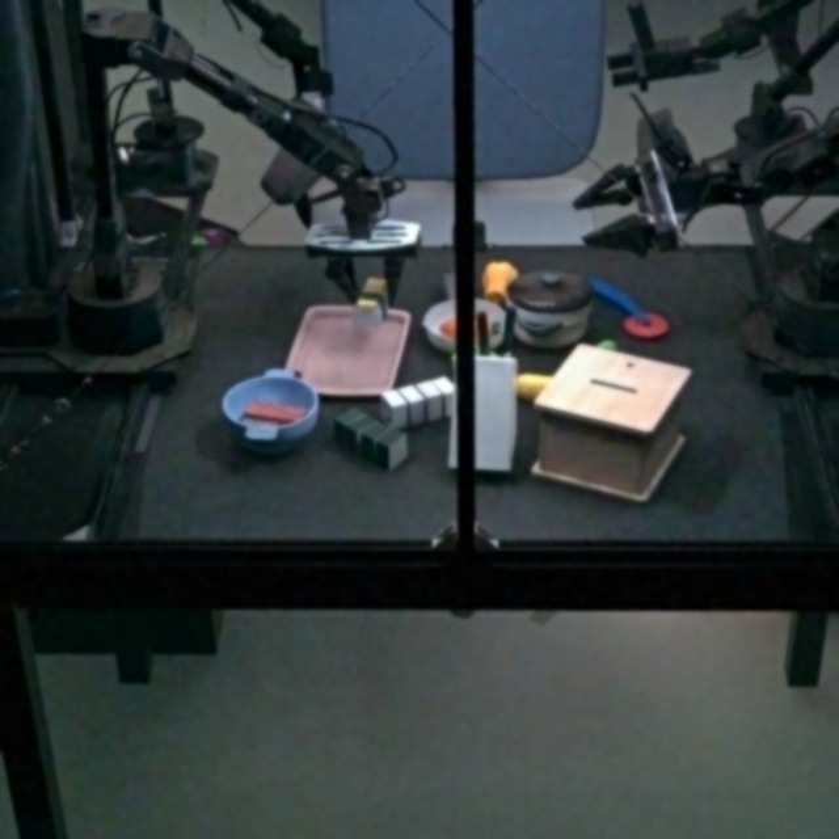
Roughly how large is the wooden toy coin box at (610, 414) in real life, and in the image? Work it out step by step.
Actual size ≈ 18.3 cm
Edge pixels: (592, 493), (625, 354)
Size in pixels = √((625 - 592)² + (493 - 354)²) = 143 px
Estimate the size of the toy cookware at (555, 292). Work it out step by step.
Actual size ≈ 12.1 cm
Edge pixels: (506, 292), (594, 292)
Size in pixels = 594 - 506 = 88 px
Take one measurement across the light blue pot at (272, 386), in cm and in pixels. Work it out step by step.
Actual size ≈ 12.1 cm
Edge pixels: (231, 432), (316, 393)
Size in pixels = √((316 - 231)² + (432 - 393)²) = 94 px
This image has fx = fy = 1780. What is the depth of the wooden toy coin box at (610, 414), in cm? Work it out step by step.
Distance = focal length × actual size / size in pixels = 1780 × 18.3 / 143 = 227.8 cm
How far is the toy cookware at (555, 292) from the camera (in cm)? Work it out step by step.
Distance = focal length × actual size / size in pixels = 1780 × 12.1 / 88 = 244.8 cm
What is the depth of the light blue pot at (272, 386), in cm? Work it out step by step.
Distance = focal length × actual size / size in pixels = 1780 × 12.1 / 94 = 229.1 cm
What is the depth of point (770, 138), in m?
2.727
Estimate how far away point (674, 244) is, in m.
2.204
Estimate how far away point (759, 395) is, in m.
2.320
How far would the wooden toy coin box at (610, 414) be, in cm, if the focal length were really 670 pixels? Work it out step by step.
Distance = focal length × actual size / size in pixels = 670 × 18.3 / 143 = 85.7 cm
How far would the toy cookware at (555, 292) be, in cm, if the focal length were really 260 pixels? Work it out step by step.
Distance = focal length × actual size / size in pixels = 260 × 12.1 / 88 = 35.8 cm
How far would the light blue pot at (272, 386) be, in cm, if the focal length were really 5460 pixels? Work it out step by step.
Distance = focal length × actual size / size in pixels = 5460 × 12.1 / 94 = 702.8 cm
